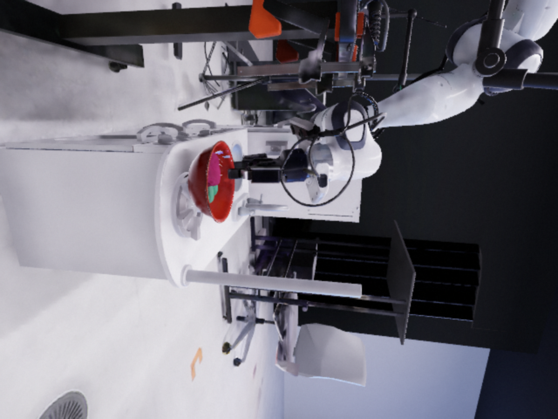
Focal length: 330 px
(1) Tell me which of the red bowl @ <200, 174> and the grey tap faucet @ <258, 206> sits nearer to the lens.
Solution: the red bowl
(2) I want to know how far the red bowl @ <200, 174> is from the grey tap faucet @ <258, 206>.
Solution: 448 mm
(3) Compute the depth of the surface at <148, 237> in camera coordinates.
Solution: 692 mm
